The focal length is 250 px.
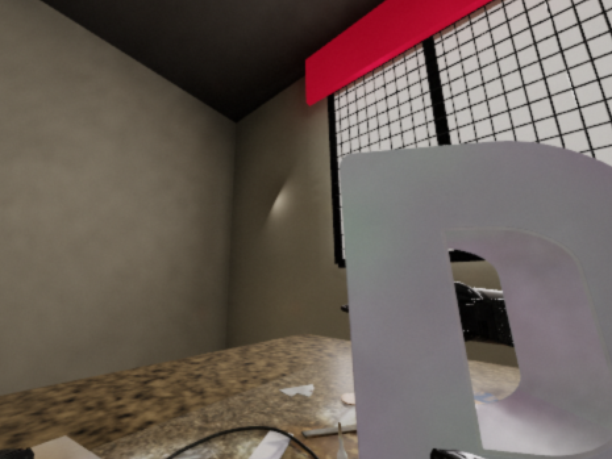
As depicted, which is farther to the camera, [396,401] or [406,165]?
[406,165]

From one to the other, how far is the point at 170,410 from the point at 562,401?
720 mm

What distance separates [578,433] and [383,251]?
0.333 feet

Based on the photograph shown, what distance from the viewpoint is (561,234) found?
0.132 metres

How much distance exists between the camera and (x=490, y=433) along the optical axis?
4.81 inches

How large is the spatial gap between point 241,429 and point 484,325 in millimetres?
522

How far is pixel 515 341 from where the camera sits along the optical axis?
0.162 meters

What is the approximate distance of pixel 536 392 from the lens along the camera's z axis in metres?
0.146

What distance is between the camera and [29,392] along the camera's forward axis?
0.553 meters

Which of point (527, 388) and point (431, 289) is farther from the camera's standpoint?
point (527, 388)

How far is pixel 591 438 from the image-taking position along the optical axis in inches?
4.51

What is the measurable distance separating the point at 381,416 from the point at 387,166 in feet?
0.389

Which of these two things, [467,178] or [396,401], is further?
[467,178]

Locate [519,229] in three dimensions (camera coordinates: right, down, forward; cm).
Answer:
(9.4, 0.1, 13.3)

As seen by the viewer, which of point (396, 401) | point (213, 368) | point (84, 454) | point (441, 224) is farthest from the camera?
point (213, 368)

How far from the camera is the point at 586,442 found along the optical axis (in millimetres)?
114

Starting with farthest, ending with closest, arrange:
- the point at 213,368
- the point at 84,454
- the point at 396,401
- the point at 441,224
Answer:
the point at 213,368
the point at 84,454
the point at 441,224
the point at 396,401

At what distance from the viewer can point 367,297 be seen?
0.405ft

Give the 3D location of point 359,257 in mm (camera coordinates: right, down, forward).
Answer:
(23, 15, 129)

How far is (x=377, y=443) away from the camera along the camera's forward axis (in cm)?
10.7

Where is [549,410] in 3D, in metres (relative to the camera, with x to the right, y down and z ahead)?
(0.108, 0.086, 0.134)

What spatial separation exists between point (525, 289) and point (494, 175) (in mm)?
66

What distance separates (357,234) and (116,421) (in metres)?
0.721
